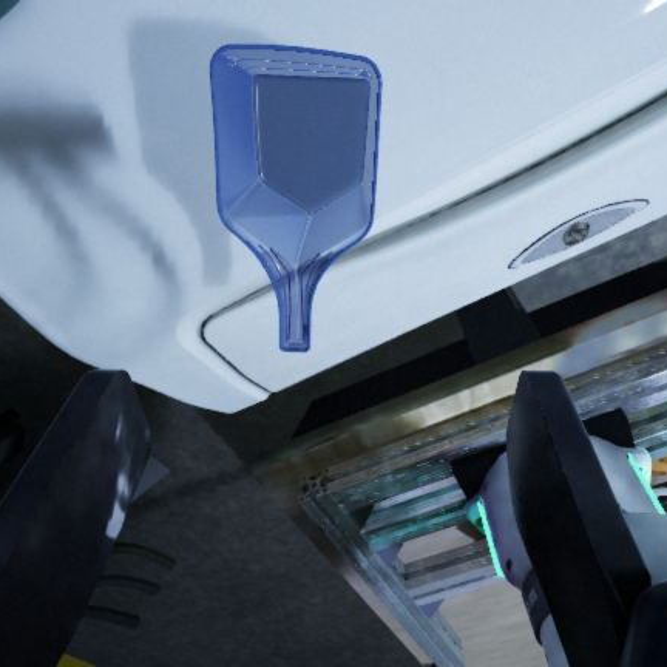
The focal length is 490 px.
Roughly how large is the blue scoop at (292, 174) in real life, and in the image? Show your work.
Physical size ≈ 13.0 cm
Edge pixels: (287, 351), (297, 46)
Apparent size = √((297 − 287)² + (351 − 46)²) = 305 px
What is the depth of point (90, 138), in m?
0.247
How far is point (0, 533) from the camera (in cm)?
6.2
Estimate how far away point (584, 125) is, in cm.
27.0
